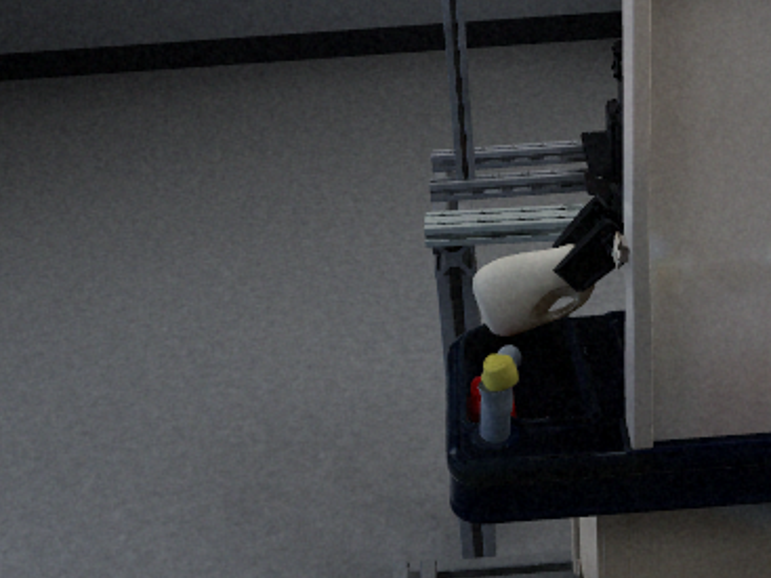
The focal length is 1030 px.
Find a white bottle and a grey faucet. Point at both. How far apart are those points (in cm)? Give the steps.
White bottle: pixel (507, 286), depth ≈ 72.9 cm
Grey faucet: pixel (498, 366), depth ≈ 62.8 cm
Offset across the image ≈ 4.3 cm
Depth offset = 72.9 - 62.8 = 10.1 cm
Total distance = √(offset across the image² + depth offset²) = √(4.3² + 10.1²) = 11.0 cm
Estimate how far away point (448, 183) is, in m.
1.055
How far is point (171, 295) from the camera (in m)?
2.089
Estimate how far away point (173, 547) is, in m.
1.380
